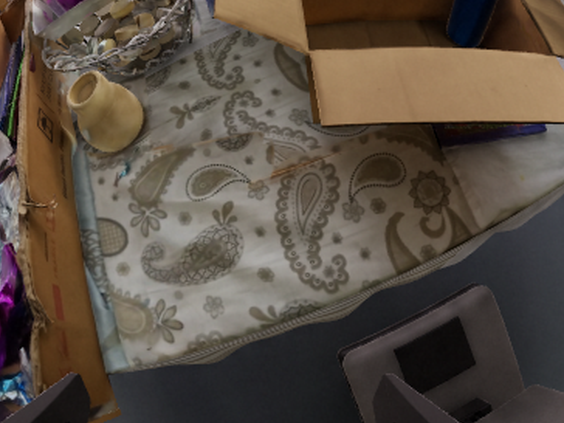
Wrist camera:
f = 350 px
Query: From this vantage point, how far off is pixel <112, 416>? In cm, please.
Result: Approximately 30.0 centimeters.
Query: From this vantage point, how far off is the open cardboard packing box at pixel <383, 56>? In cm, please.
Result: Approximately 25.5 centimeters.
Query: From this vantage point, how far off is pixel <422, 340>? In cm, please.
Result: Approximately 81.3 centimeters.
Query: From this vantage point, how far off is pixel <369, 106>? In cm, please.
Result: Approximately 23.8 centimeters.
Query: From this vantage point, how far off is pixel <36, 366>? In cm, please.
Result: Approximately 21.3 centimeters.
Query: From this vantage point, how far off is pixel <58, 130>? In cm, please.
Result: Approximately 37.9 centimeters.
